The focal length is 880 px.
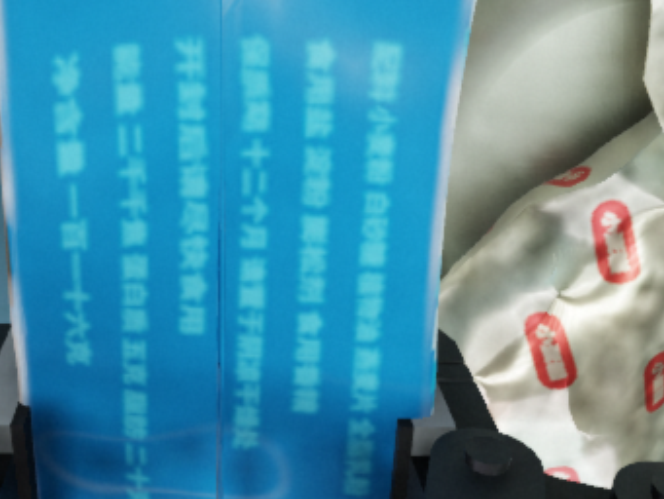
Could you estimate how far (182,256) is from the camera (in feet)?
0.315

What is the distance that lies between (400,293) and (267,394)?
2.0cm

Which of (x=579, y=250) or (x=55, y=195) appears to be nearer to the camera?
(x=55, y=195)

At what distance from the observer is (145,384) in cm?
10.3

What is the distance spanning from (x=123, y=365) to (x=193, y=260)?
0.016 metres

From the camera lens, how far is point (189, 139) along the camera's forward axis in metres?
0.090

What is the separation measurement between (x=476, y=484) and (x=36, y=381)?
5.2cm

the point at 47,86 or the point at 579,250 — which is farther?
the point at 579,250

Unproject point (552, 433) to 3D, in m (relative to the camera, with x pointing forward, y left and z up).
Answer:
(0.207, -0.049, -0.041)

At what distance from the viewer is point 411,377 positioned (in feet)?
0.344

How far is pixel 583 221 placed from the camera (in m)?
0.197

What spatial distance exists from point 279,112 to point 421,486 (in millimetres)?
46

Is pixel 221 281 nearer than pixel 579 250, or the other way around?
pixel 221 281

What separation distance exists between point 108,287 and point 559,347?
0.402 feet

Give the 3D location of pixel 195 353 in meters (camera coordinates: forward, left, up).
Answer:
(0.101, 0.016, -0.012)

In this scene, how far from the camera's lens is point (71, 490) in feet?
0.354

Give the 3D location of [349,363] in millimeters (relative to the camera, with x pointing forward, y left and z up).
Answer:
(103, -2, -13)

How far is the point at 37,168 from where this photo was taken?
3.56 inches

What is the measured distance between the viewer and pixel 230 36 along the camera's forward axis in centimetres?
8.6

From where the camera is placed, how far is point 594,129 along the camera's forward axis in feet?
0.735

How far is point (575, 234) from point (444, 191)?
0.357 feet
